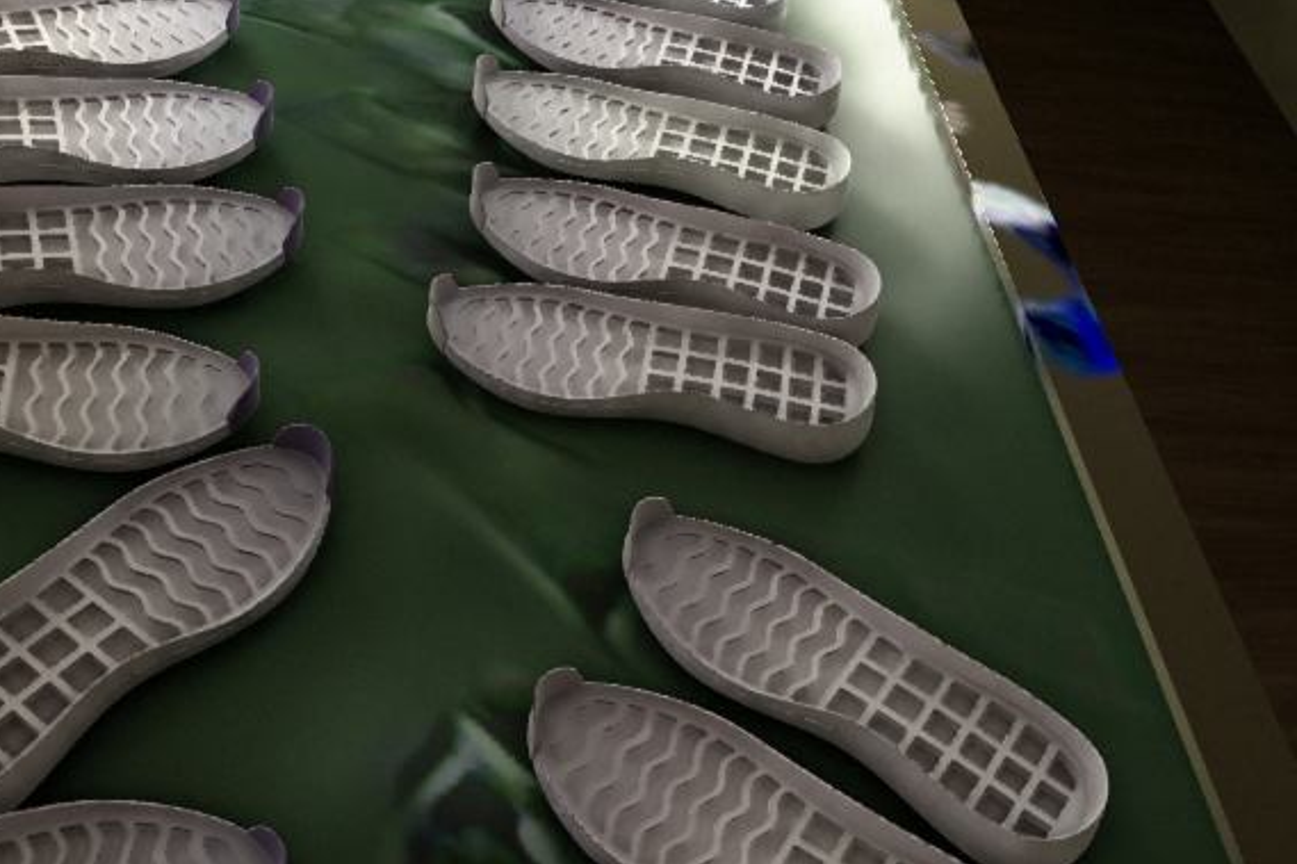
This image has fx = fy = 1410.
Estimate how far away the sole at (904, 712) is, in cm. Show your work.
Physical size ~ 22.6 cm
Edges: (629, 533), (1093, 836)
Size in the image = sqrt((1093 - 629)**2 + (836 - 533)**2) = 554 px
Distance from the camera = focal length * physical size / size in the image = 1410 * 22.6 / 554 = 57.5 cm
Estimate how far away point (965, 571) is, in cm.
66.4
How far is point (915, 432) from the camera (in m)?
0.720
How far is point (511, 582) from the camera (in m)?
0.618
